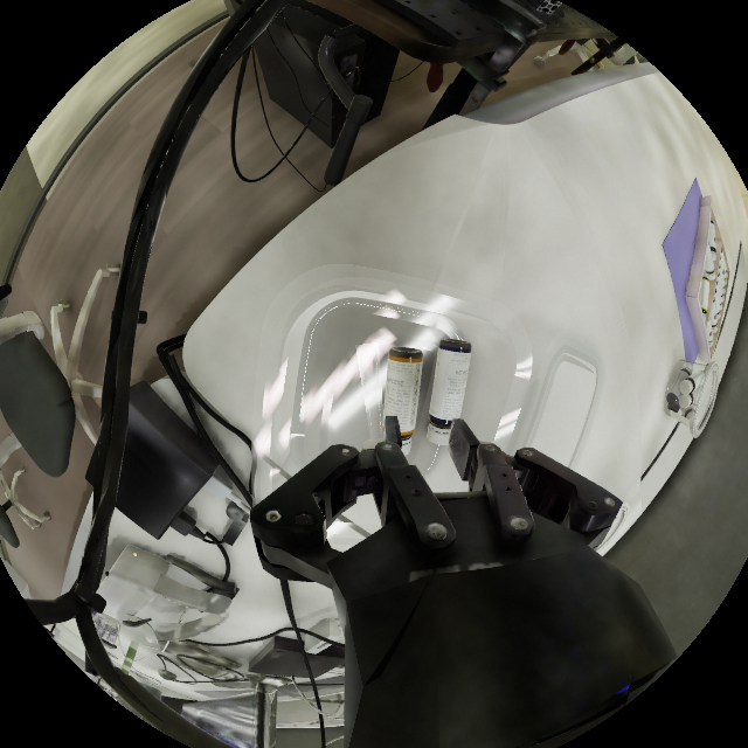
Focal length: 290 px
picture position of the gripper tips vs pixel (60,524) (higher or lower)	higher
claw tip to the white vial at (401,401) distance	0.029 metres
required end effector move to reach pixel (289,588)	left 0.128 metres; down 0.231 metres; forward 0.031 metres
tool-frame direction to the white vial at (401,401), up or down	up
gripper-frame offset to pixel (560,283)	right 0.140 metres; up 0.102 metres; forward 0.072 metres
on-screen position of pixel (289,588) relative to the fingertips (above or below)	below
